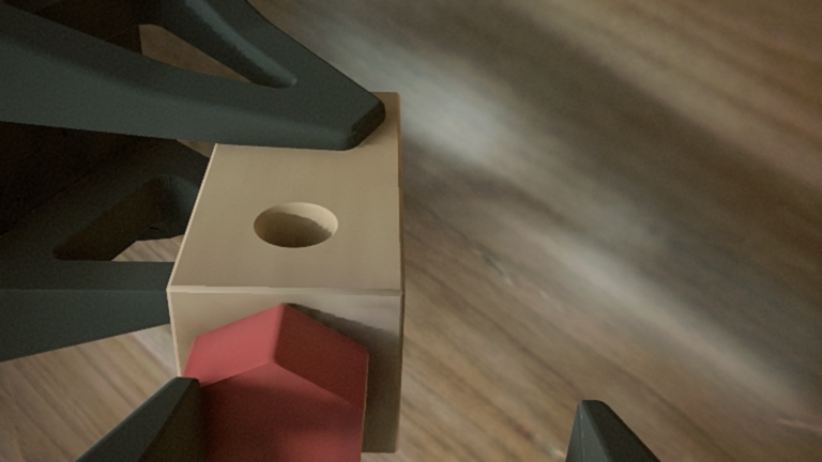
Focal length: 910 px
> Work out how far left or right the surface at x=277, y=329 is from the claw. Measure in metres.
0.013 metres left
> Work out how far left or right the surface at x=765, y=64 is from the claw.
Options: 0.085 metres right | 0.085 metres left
0.085 metres right
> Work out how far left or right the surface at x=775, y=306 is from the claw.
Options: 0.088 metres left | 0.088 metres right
0.088 metres right
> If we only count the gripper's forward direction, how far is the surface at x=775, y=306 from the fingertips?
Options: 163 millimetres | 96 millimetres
96 millimetres
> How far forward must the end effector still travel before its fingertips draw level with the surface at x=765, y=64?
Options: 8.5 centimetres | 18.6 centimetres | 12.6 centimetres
12.6 centimetres
